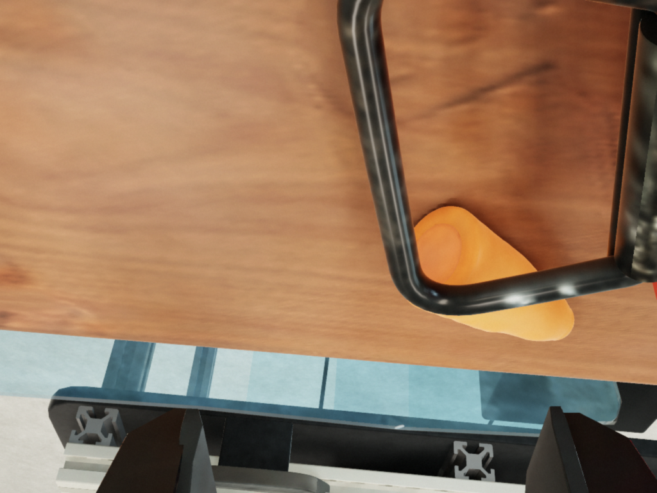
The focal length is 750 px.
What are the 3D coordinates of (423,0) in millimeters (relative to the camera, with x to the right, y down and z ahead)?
(21, -54, 165)

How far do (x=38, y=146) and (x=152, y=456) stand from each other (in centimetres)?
12.9

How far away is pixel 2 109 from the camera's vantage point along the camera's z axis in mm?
199

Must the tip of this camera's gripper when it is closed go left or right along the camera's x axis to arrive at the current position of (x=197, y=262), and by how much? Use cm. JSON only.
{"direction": "left", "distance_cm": 5.0}

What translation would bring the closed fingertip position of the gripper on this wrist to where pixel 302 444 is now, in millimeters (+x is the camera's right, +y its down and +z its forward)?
(-21, 70, 260)

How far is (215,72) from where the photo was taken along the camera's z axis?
0.606 feet

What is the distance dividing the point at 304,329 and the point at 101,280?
7.4 cm

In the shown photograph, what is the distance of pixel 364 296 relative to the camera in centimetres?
25.6

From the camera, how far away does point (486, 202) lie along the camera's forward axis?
0.215 m

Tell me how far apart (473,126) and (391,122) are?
0.056 meters

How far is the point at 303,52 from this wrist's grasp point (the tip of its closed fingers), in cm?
9.6

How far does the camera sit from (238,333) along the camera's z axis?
0.280 meters

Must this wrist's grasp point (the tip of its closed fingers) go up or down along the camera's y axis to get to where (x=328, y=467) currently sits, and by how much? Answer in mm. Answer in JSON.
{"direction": "down", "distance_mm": 73}

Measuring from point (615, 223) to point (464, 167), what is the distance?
0.165ft

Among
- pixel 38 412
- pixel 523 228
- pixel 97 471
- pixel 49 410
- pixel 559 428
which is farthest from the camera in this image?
pixel 38 412

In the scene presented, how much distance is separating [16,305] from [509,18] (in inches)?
7.96

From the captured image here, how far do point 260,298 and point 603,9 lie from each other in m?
0.146

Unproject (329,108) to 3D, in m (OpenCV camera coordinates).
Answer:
(0.000, -0.035, 0.191)

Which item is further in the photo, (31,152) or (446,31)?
(31,152)

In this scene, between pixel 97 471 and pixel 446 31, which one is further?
pixel 97 471

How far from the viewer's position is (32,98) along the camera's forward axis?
195mm

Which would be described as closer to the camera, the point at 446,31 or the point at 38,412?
the point at 446,31

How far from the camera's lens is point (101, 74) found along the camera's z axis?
0.187m

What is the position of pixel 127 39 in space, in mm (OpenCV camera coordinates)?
(-48, -49, 179)

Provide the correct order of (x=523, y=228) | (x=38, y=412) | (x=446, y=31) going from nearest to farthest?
(x=446, y=31) < (x=523, y=228) < (x=38, y=412)

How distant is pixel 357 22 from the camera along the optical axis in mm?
125

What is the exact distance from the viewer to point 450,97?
0.186 m
